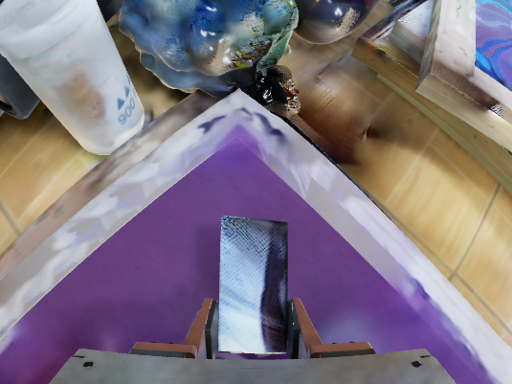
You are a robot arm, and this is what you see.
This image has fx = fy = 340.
What is the fingertip distance to the white container at <81, 68>?
(A) 22.8 cm
(B) 12.6 cm
A
